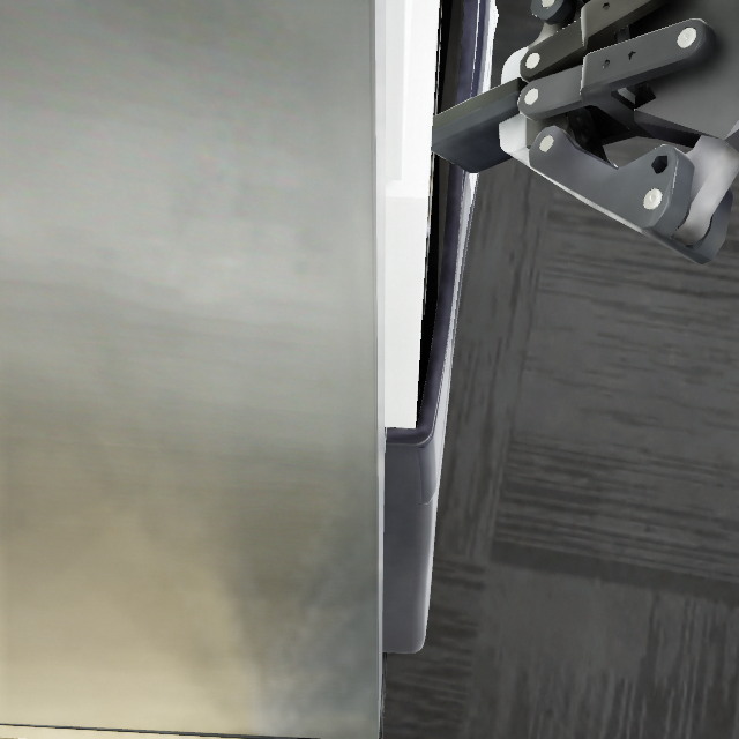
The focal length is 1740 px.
is the surface at column 38, row 313 behind the surface at column 625, row 698 depth-wise
Answer yes or no. No
Between the surface at column 591, row 413 and the surface at column 62, row 134, what's closest to the camera? The surface at column 62, row 134
Can you tell how far the surface at column 184, row 521 is from the camera? 547 millimeters
